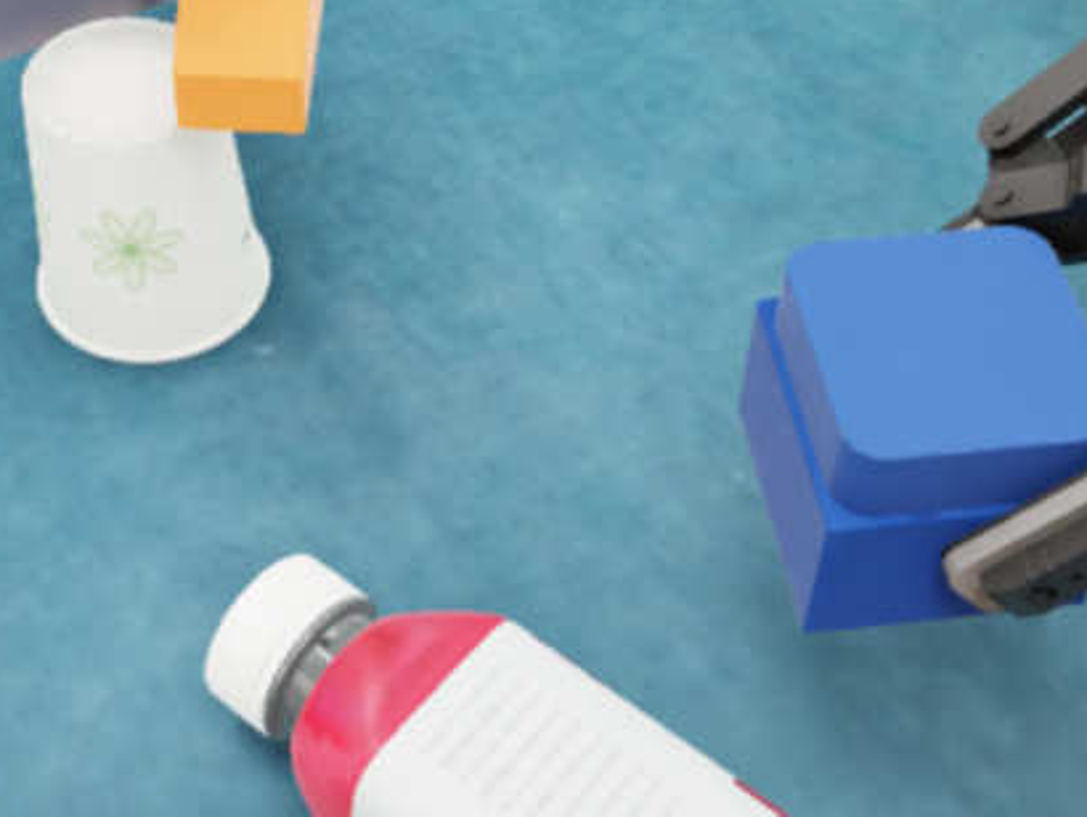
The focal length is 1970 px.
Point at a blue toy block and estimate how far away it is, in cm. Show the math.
Position in the image: (926, 330)
Endpoints: (913, 233), (954, 617)
Apparent span = sqrt((954 - 913)^2 + (617 - 233)^2) = 386 px
Physical span ≈ 8.3 cm
Depth = focal length * physical span / apparent span = 1970 * 8.3 / 386 = 42.4 cm
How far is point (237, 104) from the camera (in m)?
0.49
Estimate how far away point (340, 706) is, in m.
0.44
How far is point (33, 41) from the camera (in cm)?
89.2
